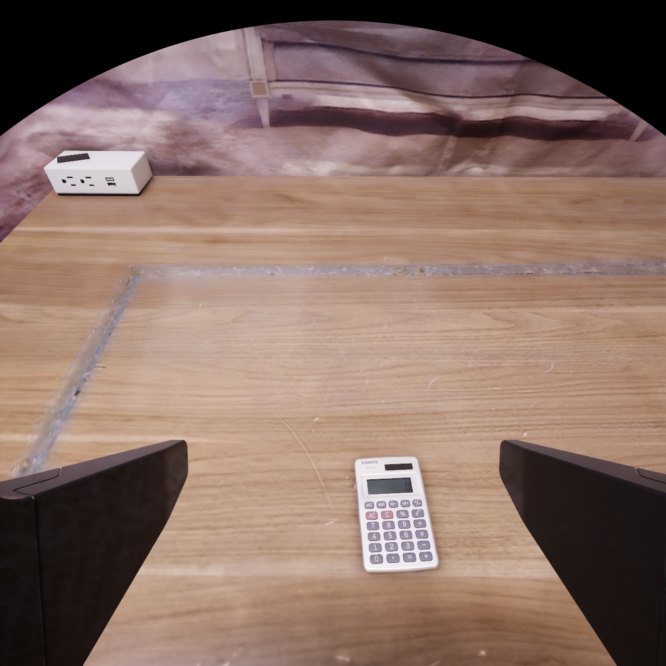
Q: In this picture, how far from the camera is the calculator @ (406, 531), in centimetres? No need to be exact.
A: 31
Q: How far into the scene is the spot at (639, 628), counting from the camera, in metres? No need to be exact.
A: 0.07
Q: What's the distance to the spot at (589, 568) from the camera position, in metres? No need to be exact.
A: 0.08
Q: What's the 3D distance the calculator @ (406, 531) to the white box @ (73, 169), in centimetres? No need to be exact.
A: 71
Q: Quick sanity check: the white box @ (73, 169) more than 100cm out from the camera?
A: no
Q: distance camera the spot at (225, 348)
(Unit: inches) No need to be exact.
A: 18
